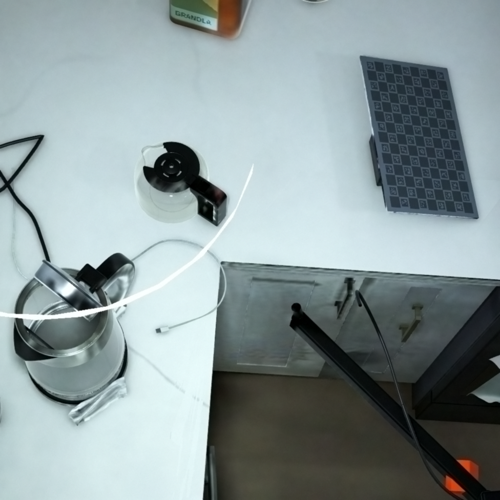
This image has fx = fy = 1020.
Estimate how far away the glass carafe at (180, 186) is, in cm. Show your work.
Real size ≈ 13.8 cm
Opposite edges: (178, 223), (183, 142)
Size in pixels = √((183 - 178)² + (223 - 142)²) = 81 px
Distance = focal length × real size / size in pixels = 1020 × 13.8 / 81 = 173.8 cm
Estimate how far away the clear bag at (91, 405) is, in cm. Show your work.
Real size ≈ 10.0 cm
Opposite edges: (71, 419), (125, 384)
Size in pixels = √((125 - 71)² + (419 - 384)²) = 64 px
Distance = focal length × real size / size in pixels = 1020 × 10.0 / 64 = 159.4 cm
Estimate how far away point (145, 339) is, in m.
1.67
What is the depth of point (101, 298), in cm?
143.9
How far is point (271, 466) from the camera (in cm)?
251.4
